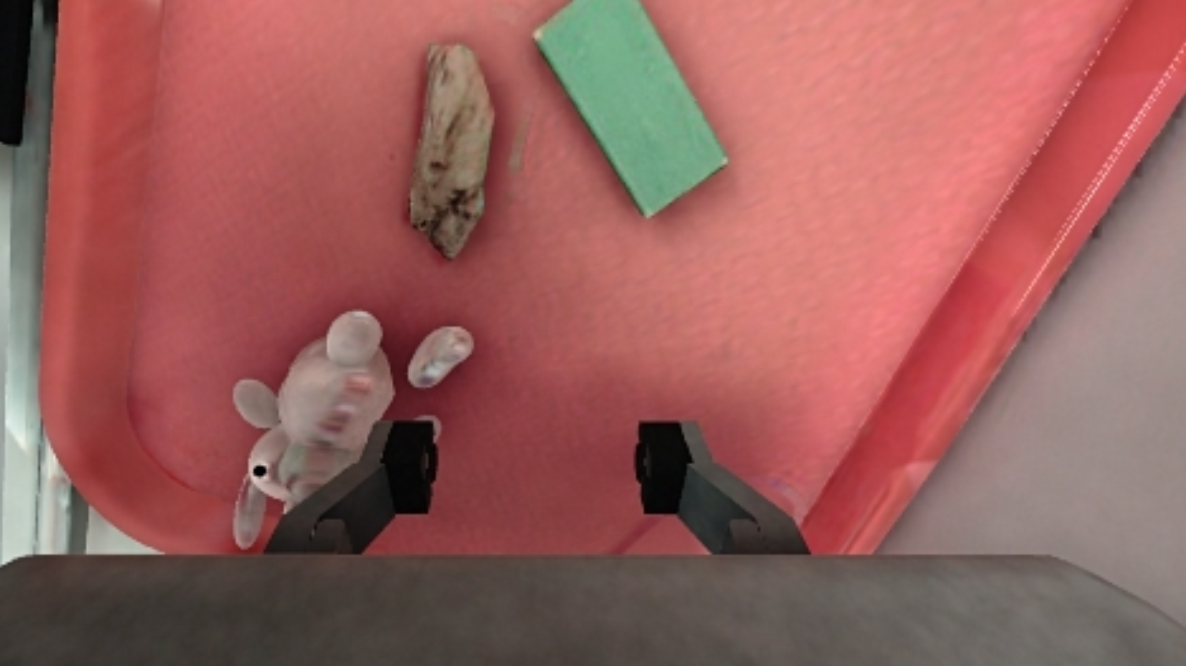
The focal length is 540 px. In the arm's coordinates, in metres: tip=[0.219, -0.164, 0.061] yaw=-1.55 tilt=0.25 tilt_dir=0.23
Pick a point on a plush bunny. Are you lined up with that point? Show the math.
Plush bunny: pixel (361, 383)
Going straight down, the gripper lands at: (543, 366)
Offset right in the picture ≈ -0.057 m
Offset up in the picture ≈ 0.003 m
Picture right, in the arm's axes = (cos(yaw), sin(yaw)) = (cos(-1.55), sin(-1.55)) = (0.021, -1.000)
Picture up, in the arm's axes = (-sin(yaw), cos(yaw)) = (1.000, 0.021)
Move = offset right × picture right + offset up × picture up = -0.057 × (0.021, -1.000) + 0.003 × (1.000, 0.021) = (0.002, 0.057) m
Goal = tip + move = (0.219, -0.164) + (0.002, 0.057) = (0.221, -0.107) m
Distance to move = √(0.002² + 0.057²) = 0.057 m
Lined up (within 0.02 m)? 0.057 ≥ 0.02, so no
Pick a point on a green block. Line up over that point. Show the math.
Green block: pixel (644, 148)
Going straight down, the gripper lands at: (543, 366)
Offset right in the picture ≈ 0.031 m
Offset up in the picture ≈ 0.073 m
Picture right, in the arm's axes = (cos(yaw), sin(yaw)) = (cos(-1.55), sin(-1.55)) = (0.021, -1.000)
Picture up, in the arm's axes = (-sin(yaw), cos(yaw)) = (1.000, 0.021)
Move = offset right × picture right + offset up × picture up = 0.031 × (0.021, -1.000) + 0.073 × (1.000, 0.021) = (0.074, -0.029) m
Goal = tip + move = (0.219, -0.164) + (0.074, -0.029) = (0.293, -0.193) m
Distance to move = √(0.074² + (-0.029)²) = 0.079 m
Already lined up (within 0.02 m)? 0.079 ≥ 0.02, so no
